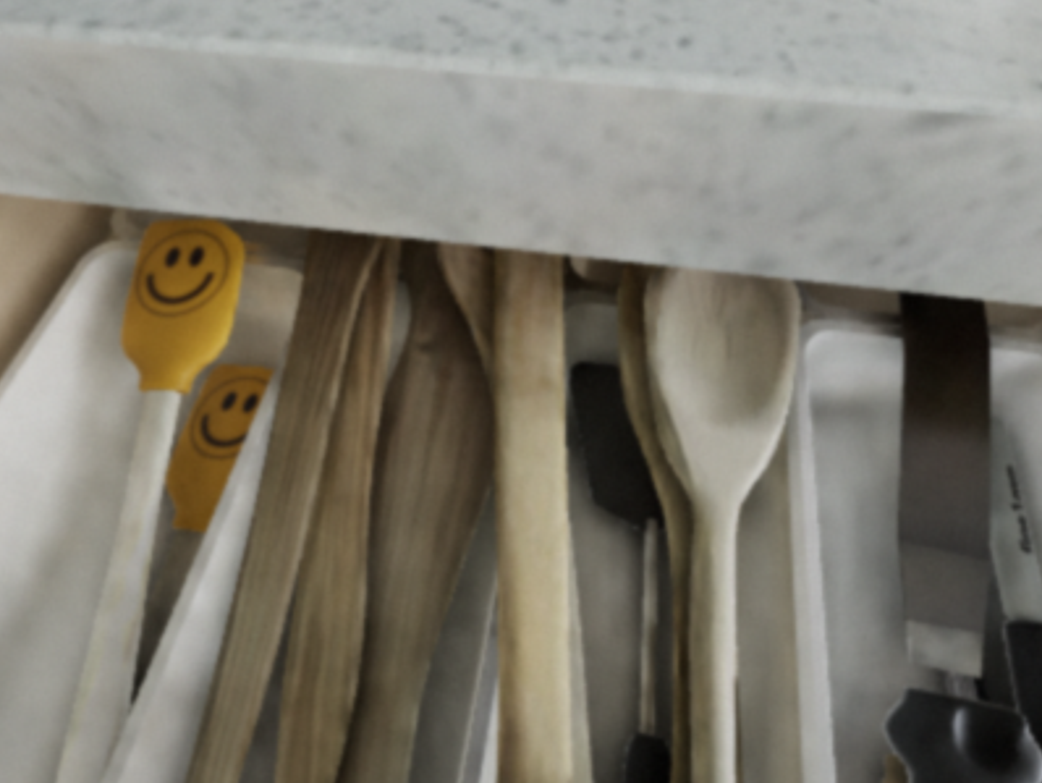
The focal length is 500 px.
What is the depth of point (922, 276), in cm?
9.7
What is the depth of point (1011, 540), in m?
0.17
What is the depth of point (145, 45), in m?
0.08
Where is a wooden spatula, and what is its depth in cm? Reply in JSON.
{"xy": [540, 760], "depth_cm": 11.5}
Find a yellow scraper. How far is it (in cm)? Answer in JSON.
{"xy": [176, 333], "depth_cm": 18.7}
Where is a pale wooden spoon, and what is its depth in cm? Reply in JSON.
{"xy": [723, 354], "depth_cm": 16.3}
